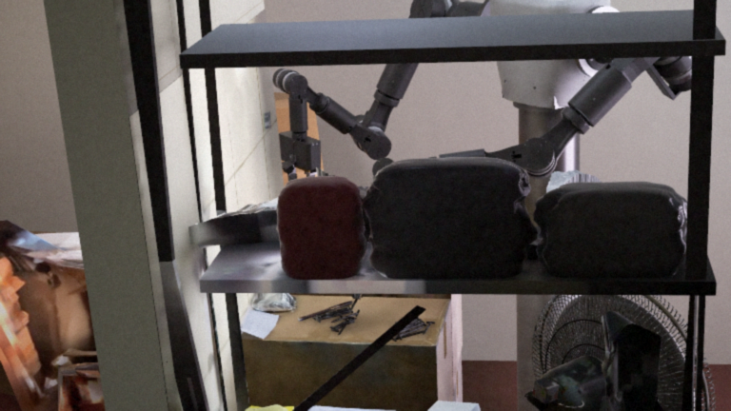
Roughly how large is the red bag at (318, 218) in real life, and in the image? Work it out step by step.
Real size ≈ 18.2 cm
Edges: (313, 176), (327, 279)
Size in the image = √((327 − 313)² + (279 − 176)²) = 104 px
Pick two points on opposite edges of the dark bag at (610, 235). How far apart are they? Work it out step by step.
Real size ≈ 16.4 cm
Edges: (610, 181), (610, 277)
Size in the image = 277 − 181 = 96 px
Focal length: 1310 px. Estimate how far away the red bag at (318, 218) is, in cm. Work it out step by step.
Depth = focal length × real size ÷ size in the image = 1310 × 18.2 ÷ 104 = 229.2 cm
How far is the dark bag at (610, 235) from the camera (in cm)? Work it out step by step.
Depth = focal length × real size ÷ size in the image = 1310 × 16.4 ÷ 96 = 223.8 cm
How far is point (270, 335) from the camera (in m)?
2.86
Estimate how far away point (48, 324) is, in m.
4.34
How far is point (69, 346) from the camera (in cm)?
436.4
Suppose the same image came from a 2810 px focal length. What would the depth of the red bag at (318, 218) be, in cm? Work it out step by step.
Depth = focal length × real size ÷ size in the image = 2810 × 18.2 ÷ 104 = 491.8 cm
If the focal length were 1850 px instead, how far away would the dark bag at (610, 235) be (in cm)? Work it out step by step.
Depth = focal length × real size ÷ size in the image = 1850 × 16.4 ÷ 96 = 316.0 cm
